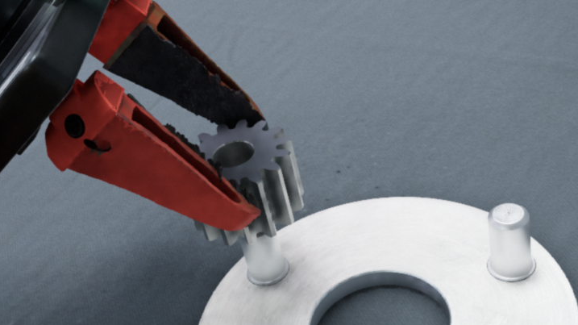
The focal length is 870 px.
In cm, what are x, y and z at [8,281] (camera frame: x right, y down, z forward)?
(-12.4, 5.3, 38.2)

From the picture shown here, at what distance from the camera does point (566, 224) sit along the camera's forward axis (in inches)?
13.40

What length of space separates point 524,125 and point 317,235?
11.5 cm

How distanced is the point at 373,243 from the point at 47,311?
5.49 inches

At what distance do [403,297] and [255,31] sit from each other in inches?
9.49

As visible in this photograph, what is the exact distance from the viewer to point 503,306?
30.4 cm

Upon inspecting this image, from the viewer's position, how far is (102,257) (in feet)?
1.25

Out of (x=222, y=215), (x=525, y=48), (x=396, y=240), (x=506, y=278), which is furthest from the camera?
(x=525, y=48)

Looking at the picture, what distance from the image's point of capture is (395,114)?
42.3 centimetres

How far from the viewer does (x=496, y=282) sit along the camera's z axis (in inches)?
12.32

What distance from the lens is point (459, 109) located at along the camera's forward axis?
416 mm

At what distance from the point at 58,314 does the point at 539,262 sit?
194 millimetres

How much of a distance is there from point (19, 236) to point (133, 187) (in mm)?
154

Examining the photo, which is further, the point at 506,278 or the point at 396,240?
the point at 396,240

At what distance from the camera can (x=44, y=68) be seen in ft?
0.74

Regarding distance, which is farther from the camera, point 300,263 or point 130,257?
point 130,257

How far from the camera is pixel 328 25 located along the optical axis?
50.8 cm

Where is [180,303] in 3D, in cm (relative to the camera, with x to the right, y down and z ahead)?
(-4.4, 5.7, 34.9)

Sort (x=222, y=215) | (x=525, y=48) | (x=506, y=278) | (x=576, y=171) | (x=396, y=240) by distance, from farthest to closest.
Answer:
(x=525, y=48)
(x=576, y=171)
(x=396, y=240)
(x=506, y=278)
(x=222, y=215)

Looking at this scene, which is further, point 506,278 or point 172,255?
point 172,255

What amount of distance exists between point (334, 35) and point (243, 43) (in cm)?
5.5

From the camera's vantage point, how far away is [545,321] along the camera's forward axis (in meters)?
0.29

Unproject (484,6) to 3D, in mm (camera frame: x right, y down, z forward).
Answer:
(109, -87, 489)
